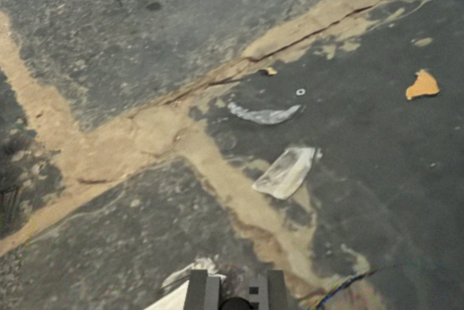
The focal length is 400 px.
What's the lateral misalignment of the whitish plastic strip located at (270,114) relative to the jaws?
25 mm right
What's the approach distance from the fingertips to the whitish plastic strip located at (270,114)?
about 319 mm
